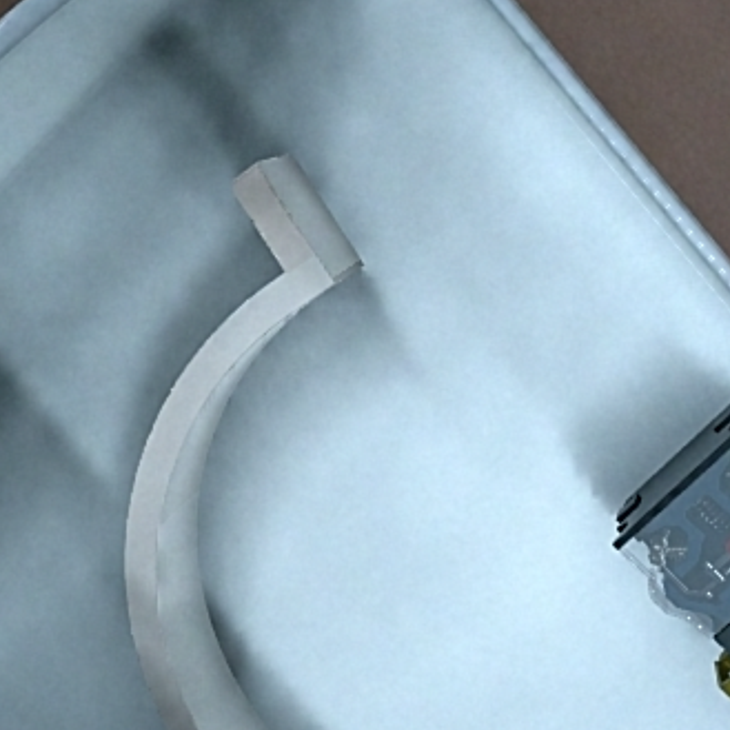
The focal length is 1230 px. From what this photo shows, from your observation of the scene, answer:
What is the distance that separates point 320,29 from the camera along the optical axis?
245mm

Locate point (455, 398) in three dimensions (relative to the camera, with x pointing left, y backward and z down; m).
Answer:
(-0.019, -0.257, 0.007)

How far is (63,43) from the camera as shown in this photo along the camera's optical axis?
22.0 cm

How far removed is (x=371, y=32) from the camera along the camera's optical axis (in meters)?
0.24

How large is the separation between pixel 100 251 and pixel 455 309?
0.08 m

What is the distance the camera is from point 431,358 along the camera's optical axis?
0.26 m

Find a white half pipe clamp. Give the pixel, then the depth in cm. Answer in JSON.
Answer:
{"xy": [311, 262], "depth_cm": 23.2}

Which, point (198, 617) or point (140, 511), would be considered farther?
point (198, 617)

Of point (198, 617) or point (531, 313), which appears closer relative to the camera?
point (531, 313)

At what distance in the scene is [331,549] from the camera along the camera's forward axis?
27.1 centimetres

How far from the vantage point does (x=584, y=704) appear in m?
0.27

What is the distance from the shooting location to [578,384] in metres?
0.25

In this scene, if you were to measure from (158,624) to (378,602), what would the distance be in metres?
0.05

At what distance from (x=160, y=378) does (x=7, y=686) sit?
3.62 inches

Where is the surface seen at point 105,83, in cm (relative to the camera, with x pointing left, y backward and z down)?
(5.3, -25.6, -5.8)

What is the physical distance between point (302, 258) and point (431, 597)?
0.276ft

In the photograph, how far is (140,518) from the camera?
0.25m
